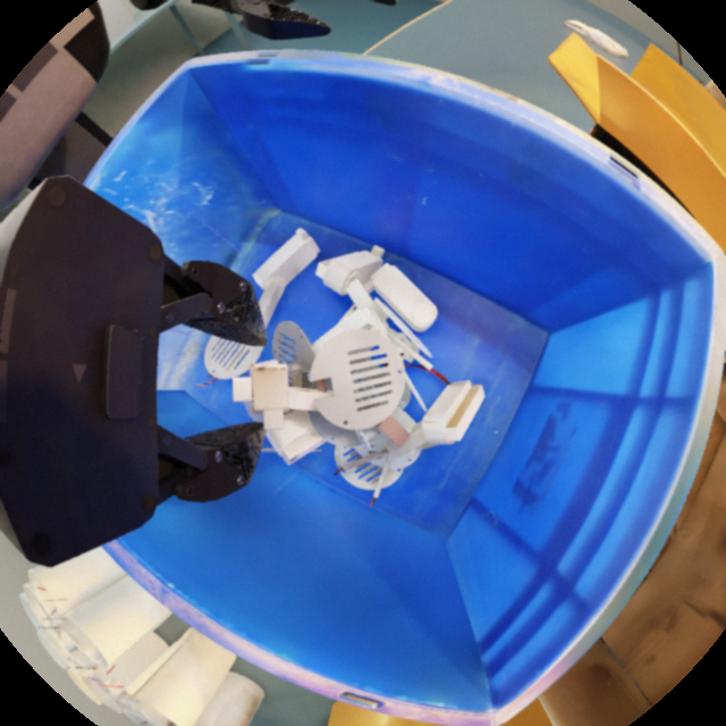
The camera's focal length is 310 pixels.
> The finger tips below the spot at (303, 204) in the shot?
yes
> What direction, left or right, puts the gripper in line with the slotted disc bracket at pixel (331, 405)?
right
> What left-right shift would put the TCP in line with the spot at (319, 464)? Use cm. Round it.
1 cm to the right
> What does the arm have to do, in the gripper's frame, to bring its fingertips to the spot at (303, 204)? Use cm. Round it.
1 cm to the left, then 19 cm up, then 9 cm forward
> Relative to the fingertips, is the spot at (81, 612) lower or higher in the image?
lower
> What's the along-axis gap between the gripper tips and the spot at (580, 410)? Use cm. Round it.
1 cm
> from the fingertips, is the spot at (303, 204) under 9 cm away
no
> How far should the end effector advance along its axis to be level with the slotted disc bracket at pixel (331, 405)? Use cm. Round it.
2 cm
